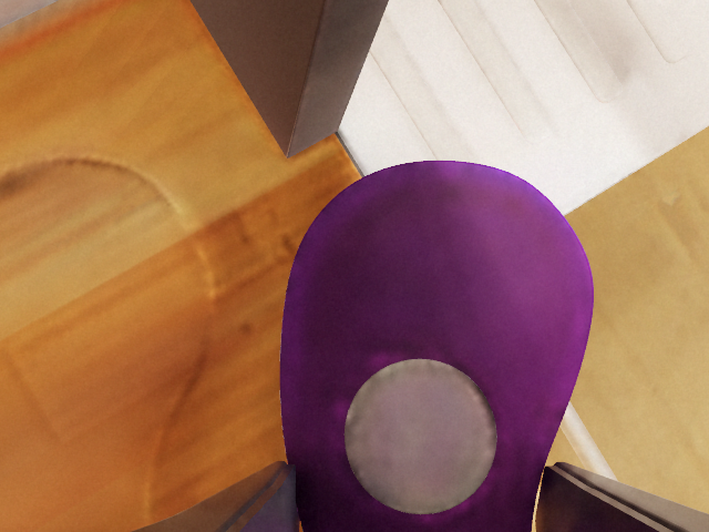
viewer distance to the purple utensil at pixel [399, 288] ... 11.2 centimeters.
pixel [643, 510] range from camera ... 7.4 centimeters.
camera-to-pixel [402, 205] distance ... 11.5 centimeters.
more remote of pixel [268, 20] and pixel [380, 427] ... Pixel [268, 20].
pixel [343, 22] distance from viewpoint ... 11.5 centimeters.
depth to pixel [403, 178] ... 11.6 centimeters.
viewer distance to pixel [289, 308] ... 11.2 centimeters.
